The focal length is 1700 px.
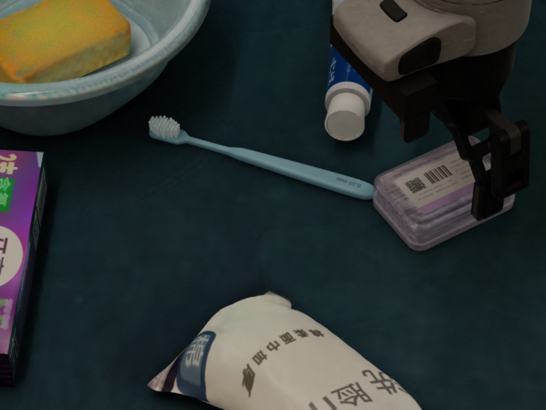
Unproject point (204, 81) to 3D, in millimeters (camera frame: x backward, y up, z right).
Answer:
(-1374, 100, -55)

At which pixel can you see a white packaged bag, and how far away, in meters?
[250, 346], 1.138 meters

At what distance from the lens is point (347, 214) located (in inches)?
50.19

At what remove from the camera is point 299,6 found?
1.435 meters

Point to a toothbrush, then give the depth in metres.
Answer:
(362, 187), 1.283 metres

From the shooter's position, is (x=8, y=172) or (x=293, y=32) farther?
(x=293, y=32)

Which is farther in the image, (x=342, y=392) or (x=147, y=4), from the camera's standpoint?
(x=147, y=4)

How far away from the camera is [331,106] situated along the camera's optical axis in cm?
130.3

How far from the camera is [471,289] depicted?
1225 millimetres

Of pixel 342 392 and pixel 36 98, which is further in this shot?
pixel 36 98

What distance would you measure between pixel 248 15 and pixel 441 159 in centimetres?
24.5

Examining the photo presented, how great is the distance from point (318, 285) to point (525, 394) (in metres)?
0.171

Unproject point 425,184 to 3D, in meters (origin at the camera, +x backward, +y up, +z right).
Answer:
(-1.260, 0.016, 0.113)

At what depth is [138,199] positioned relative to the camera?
1.288 meters

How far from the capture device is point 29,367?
118.3cm

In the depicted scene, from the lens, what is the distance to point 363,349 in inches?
46.84

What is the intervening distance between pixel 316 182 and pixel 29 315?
9.48 inches

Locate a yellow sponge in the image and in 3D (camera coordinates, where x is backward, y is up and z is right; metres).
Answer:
[70,39], at (-1.358, 0.132, -0.162)

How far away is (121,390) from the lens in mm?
1169

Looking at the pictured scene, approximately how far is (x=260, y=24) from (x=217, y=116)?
4.47 inches
